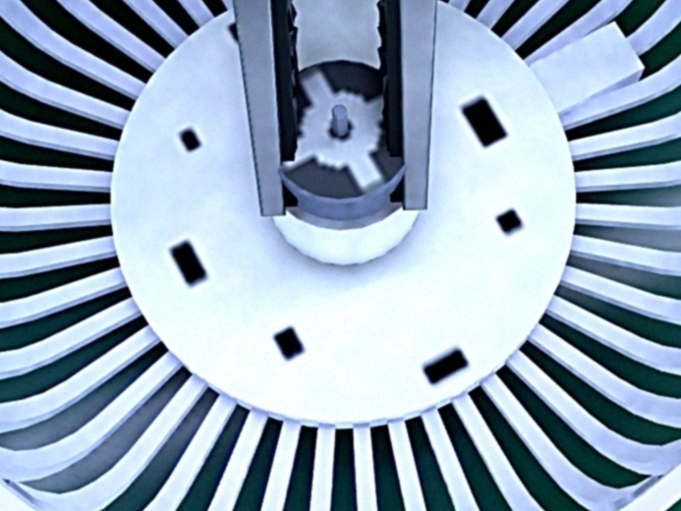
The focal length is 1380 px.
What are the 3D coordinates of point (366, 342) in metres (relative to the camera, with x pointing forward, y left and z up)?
(0.251, -0.005, -0.016)

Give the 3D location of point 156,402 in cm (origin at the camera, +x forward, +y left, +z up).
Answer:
(27.3, 3.6, -2.9)

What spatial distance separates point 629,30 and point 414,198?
8.8 centimetres

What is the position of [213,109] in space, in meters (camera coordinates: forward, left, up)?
(0.265, 0.024, 0.028)

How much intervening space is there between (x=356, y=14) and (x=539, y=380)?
0.080m

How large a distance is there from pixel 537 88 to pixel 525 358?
5.2cm

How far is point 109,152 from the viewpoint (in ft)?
0.872

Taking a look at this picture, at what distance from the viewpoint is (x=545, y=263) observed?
0.836 ft

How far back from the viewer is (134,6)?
0.899 feet

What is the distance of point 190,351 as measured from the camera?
0.826ft

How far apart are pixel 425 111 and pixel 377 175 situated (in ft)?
0.043

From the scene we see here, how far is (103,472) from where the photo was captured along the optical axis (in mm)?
270

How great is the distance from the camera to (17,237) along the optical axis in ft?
0.929

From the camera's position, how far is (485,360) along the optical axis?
250 millimetres

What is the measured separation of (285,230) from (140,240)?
0.028m

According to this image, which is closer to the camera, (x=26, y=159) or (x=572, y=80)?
(x=572, y=80)

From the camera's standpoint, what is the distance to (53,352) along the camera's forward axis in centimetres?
25.5

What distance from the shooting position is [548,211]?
25.7 centimetres
